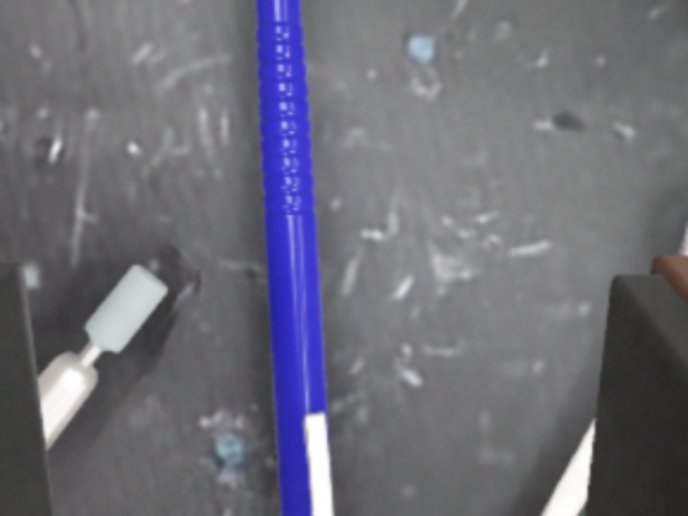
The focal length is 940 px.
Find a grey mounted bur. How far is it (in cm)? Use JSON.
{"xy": [139, 287], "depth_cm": 13.4}
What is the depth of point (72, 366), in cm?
13.3
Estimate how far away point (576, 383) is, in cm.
14.6
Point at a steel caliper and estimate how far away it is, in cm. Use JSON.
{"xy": [564, 512], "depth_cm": 14.0}
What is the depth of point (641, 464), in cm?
5.6
